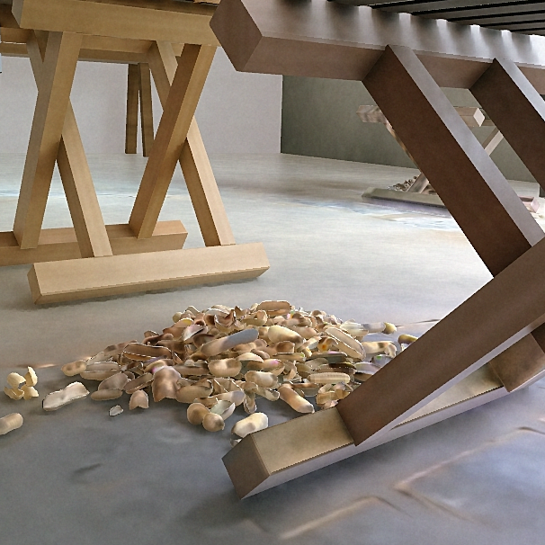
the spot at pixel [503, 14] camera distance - 445 millimetres
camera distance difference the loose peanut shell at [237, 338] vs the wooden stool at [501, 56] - 102 millimetres
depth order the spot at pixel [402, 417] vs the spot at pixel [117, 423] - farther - the spot at pixel [117, 423]
